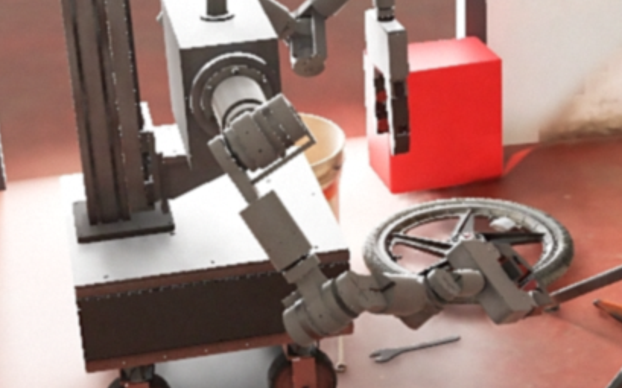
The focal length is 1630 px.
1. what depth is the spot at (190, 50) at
Approx. 2.95 metres
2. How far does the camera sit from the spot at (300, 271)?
Approx. 2.76 metres
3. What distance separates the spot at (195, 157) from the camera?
Approx. 3.04 metres
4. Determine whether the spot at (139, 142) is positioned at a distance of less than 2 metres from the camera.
No
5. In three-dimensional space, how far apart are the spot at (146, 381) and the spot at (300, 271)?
Approx. 0.56 metres
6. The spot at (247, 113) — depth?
Approx. 2.76 metres
